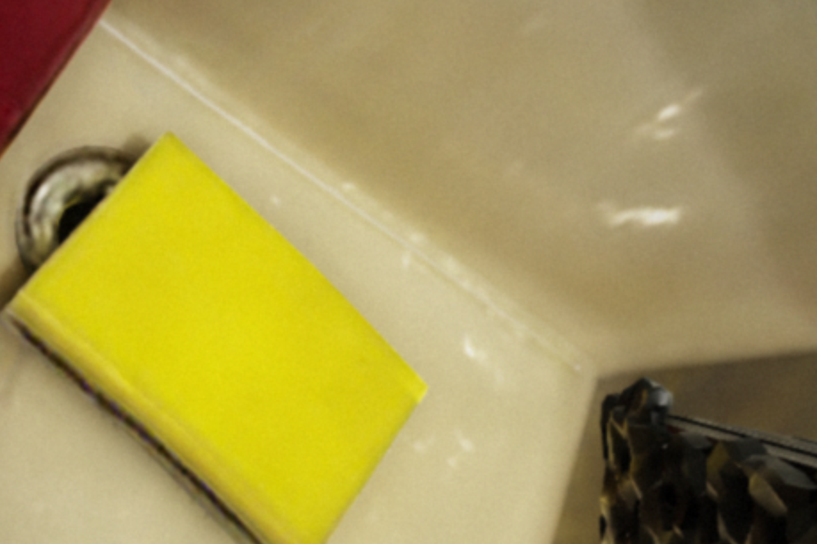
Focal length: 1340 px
How big is the gap between the gripper tips and the yellow sponge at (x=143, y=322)? (in cm) 29.8cm.
Identify whether pixel (x=113, y=155) is left or right of the gripper in the image. Left.
whats the distance to pixel (x=630, y=144) from the gripper fingers
(in cm) 31.6cm.
